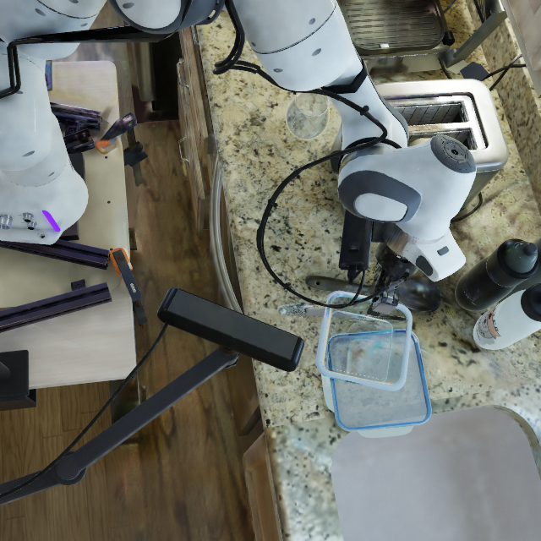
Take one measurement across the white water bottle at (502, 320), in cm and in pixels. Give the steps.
Actual size: about 7.0 cm
Edge pixels: (495, 306), (514, 342)
Apparent size = sqrt((514 - 495)^2 + (342 - 306)^2) = 41 px
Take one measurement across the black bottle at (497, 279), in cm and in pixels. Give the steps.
Actual size: about 7.2 cm
Edge pixels: (482, 259), (509, 293)
Apparent size = sqrt((509 - 482)^2 + (293 - 259)^2) = 43 px
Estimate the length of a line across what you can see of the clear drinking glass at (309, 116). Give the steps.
Actual size: about 8.5 cm
Edge pixels: (285, 116), (329, 116)
Apparent size = 329 - 285 = 44 px
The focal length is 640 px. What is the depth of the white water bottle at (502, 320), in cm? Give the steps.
Depth = focal length * actual size / apparent size = 640 * 7.0 / 41 = 109.3 cm
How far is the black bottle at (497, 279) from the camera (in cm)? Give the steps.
Depth = focal length * actual size / apparent size = 640 * 7.2 / 43 = 107.2 cm
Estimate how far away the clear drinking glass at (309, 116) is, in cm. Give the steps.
Depth = focal length * actual size / apparent size = 640 * 8.5 / 44 = 123.6 cm
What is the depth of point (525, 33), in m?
0.788
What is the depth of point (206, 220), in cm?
198.4
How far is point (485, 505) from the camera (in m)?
1.306
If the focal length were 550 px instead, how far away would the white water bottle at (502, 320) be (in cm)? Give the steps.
Depth = focal length * actual size / apparent size = 550 * 7.0 / 41 = 93.9 cm
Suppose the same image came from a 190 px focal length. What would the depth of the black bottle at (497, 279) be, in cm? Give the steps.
Depth = focal length * actual size / apparent size = 190 * 7.2 / 43 = 31.8 cm
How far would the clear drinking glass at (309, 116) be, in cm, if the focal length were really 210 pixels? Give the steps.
Depth = focal length * actual size / apparent size = 210 * 8.5 / 44 = 40.6 cm
